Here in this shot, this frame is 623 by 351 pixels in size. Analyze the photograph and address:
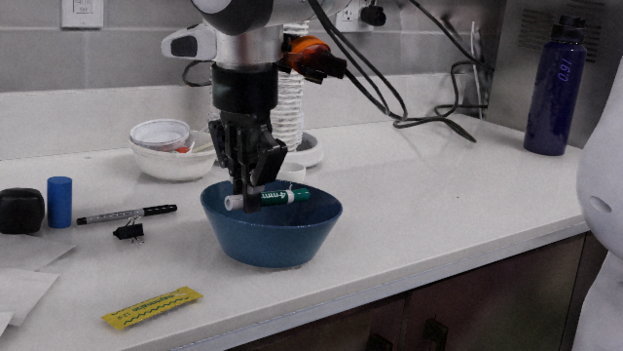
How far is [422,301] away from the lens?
0.99 metres

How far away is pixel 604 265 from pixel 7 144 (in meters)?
0.94

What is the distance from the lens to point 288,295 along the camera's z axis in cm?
81.5

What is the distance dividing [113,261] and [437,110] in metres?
1.16

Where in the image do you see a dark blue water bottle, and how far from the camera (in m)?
(562, 49), 1.500 m

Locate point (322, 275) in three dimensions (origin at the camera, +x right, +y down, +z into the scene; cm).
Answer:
(1.3, 11.9, 87.6)

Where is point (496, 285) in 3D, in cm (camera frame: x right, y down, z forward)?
(27.9, 16.5, 111.0)

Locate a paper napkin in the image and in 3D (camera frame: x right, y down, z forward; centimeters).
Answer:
[15,253], at (-33.7, 8.8, 83.9)

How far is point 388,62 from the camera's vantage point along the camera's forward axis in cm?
170.6

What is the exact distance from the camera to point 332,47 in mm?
1575

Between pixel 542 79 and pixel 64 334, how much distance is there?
1160 mm

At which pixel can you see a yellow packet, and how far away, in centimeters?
[119,320], 71.3 centimeters

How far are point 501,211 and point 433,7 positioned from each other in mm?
731

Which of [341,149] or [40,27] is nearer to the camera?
[40,27]

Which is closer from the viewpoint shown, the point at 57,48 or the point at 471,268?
the point at 471,268

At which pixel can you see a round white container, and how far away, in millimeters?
[155,136], 1188 millimeters

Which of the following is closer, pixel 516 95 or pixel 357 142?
pixel 357 142

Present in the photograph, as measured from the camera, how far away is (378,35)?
1.66 meters

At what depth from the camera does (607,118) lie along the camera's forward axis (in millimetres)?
400

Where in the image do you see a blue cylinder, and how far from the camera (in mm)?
(55,193), 907 mm

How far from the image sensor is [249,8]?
638 mm

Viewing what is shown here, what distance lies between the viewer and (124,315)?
72.1cm

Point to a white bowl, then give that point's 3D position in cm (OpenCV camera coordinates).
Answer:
(162, 161), at (-22.6, -2.1, 111.3)
